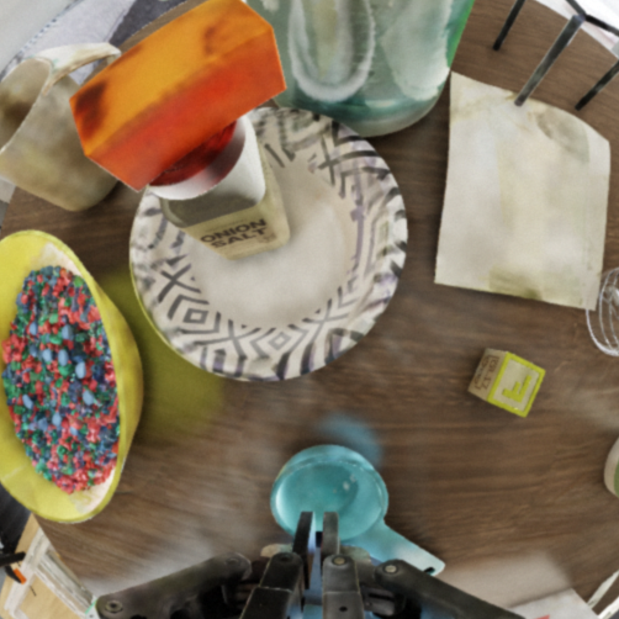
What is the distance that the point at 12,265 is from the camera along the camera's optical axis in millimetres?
173

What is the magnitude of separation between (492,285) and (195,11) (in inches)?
7.93

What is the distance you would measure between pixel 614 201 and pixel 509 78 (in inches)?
5.15

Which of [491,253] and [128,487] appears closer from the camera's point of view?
[491,253]

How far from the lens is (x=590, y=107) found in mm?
188

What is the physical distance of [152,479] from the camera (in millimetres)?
209

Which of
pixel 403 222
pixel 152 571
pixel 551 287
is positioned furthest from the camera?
pixel 152 571

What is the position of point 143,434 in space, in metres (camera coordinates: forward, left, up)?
(0.211, 0.116, -0.087)

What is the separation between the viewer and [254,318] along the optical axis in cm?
20.1

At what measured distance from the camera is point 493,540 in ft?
0.600

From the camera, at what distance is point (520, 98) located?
15.9 centimetres

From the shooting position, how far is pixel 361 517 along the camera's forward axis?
0.177 metres

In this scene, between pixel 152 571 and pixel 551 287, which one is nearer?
pixel 551 287

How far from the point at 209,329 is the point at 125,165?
11.2cm

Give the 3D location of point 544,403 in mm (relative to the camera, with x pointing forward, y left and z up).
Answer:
(185, -153, -66)

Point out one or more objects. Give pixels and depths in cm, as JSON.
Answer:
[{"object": "yellow bowl", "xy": [35, 491], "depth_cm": 16.0}, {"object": "cream napkin", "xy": [538, 164], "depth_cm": 16.7}, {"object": "orange block", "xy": [118, 121], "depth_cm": 7.0}]

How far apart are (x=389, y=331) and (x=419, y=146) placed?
123 millimetres

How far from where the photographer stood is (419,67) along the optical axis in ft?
0.451
